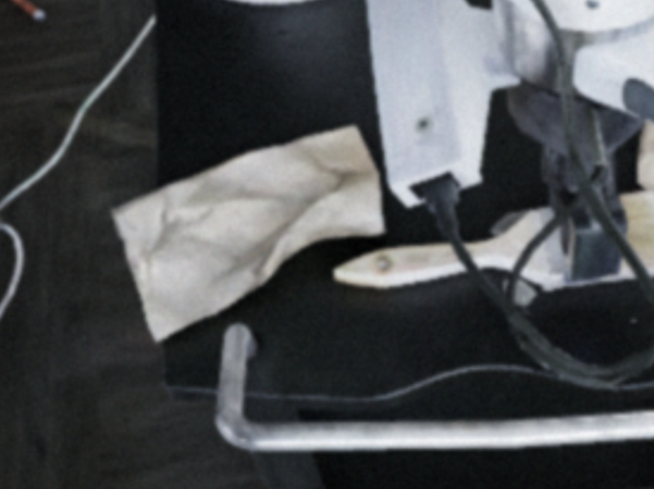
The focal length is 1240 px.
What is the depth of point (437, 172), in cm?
55.1
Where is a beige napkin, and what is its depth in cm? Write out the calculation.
Pixel: (184, 265)
Opposite edges: (133, 274), (379, 172)
Apparent size = sqrt((379 - 133)**2 + (274 - 172)**2) = 266 px
Real size ~ 16.2 cm
Depth = focal length * real size / apparent size = 1240 * 16.2 / 266 = 75.5 cm
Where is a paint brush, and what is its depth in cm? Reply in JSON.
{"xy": [371, 268], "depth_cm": 74.5}
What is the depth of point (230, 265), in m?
0.760
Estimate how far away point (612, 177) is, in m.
0.660
